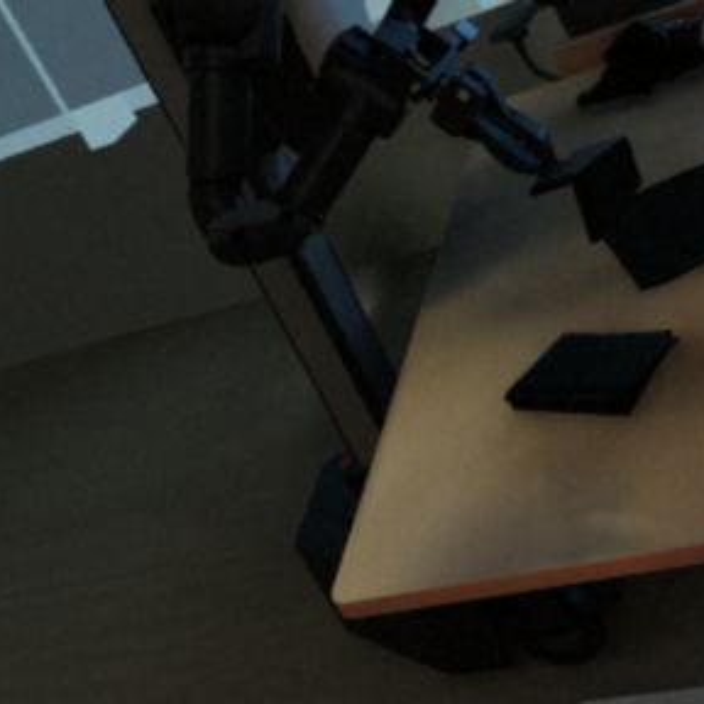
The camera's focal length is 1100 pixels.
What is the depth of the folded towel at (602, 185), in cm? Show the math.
Real span: about 10.8 cm
Opposite edges: (565, 156), (630, 207)
Span in the image = sqrt((630 - 565)^2 + (207 - 156)^2) = 83 px
Depth = focal length * real span / span in the image = 1100 * 10.8 / 83 = 143.1 cm
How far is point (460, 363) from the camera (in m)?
1.598
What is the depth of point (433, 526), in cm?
131.1
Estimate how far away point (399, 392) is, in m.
1.599
